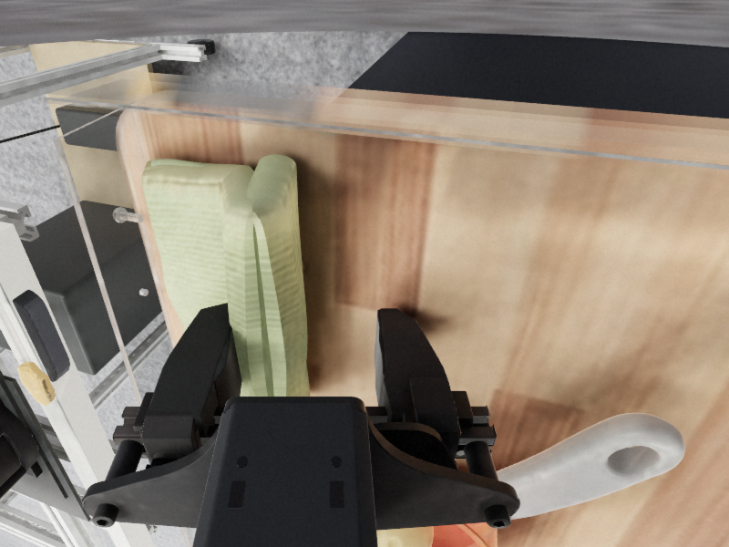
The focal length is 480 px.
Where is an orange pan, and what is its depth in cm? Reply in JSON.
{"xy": [557, 474], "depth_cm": 13.8}
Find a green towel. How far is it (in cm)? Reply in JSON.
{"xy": [200, 240], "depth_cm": 16.0}
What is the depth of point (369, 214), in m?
0.15
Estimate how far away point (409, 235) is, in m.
0.15
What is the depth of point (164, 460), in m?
0.12
